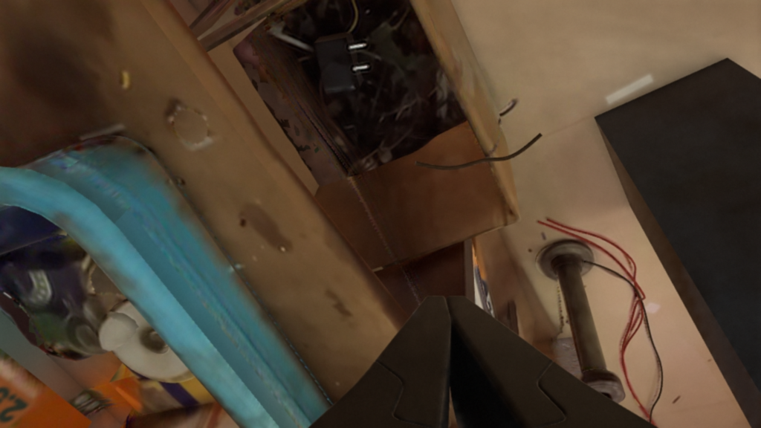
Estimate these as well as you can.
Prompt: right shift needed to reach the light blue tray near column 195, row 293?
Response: Nope

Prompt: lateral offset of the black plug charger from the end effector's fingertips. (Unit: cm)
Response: 7 cm to the left

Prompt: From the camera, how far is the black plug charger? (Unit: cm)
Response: 45 cm

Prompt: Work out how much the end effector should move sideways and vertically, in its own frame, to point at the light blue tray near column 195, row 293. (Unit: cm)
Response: 9 cm to the left; 4 cm down

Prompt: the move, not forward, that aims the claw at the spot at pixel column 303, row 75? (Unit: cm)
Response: 10 cm to the left; 3 cm up

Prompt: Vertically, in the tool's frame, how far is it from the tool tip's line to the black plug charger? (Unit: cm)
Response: 3 cm up

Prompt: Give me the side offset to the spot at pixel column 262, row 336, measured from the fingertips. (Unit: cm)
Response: 8 cm to the left

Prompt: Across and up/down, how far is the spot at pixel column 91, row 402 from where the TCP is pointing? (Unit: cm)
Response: 20 cm to the left; 16 cm down

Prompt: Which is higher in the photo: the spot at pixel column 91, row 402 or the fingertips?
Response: The fingertips

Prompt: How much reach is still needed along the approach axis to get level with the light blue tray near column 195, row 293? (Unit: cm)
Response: 8 cm

